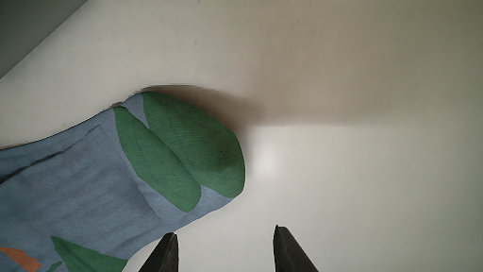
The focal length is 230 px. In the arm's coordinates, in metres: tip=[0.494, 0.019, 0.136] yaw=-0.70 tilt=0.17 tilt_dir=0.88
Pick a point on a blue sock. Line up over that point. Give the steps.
Blue sock: pixel (67, 201)
Where the gripper would land: (227, 183)
Gap right in the image ≈ -0.106 m
Gap up in the image ≈ -0.023 m
Image right, in the arm's axes = (cos(yaw), sin(yaw)) = (cos(-0.70), sin(-0.70)) = (0.765, -0.644)
Image up, in the arm's axes = (-sin(yaw), cos(yaw)) = (0.644, 0.765)
Move = gap right * image right + gap up * image up = -0.106 * (0.765, -0.644) + (-0.023) * (0.644, 0.765) = (-0.096, 0.051) m
Target = tip + move = (0.494, 0.019) + (-0.096, 0.051) = (0.398, 0.070) m
Distance to move = sqrt((-0.096)^2 + 0.051^2) = 0.109 m
Lined up before the move (within 0.02 m)? 0.109 >= 0.02, so no
